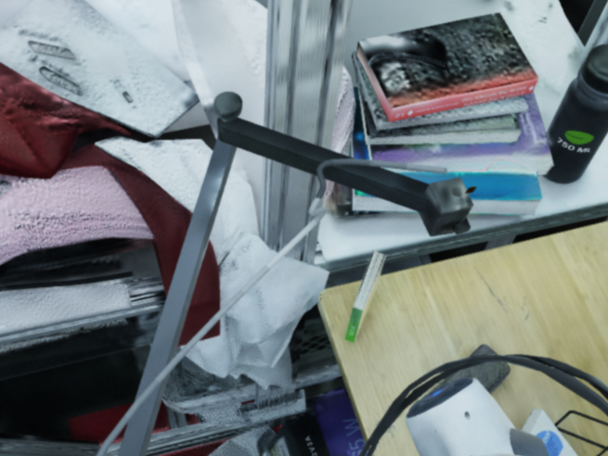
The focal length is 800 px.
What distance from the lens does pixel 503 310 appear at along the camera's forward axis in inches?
43.73

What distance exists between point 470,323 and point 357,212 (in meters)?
0.25

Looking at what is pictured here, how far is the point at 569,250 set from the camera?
3.830 feet

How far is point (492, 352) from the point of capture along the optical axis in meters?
1.04

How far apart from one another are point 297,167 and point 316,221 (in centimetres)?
8.4

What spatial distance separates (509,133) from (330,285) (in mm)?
387

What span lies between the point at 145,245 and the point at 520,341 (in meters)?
0.55

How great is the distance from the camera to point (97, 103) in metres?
1.13

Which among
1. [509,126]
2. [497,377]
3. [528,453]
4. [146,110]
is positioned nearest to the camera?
[528,453]

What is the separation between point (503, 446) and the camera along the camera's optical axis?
0.61 m

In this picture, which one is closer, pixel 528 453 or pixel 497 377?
pixel 528 453

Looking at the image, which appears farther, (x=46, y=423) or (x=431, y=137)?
(x=46, y=423)

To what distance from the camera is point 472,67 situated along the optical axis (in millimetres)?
1201

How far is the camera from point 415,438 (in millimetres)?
692

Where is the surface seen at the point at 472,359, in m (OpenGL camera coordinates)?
(0.087, -0.068, -0.415)

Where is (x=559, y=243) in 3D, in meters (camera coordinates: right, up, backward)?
(0.372, -0.023, -1.173)

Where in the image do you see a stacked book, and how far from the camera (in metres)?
(477, 79), 1.189 metres

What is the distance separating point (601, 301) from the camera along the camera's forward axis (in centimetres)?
112.6
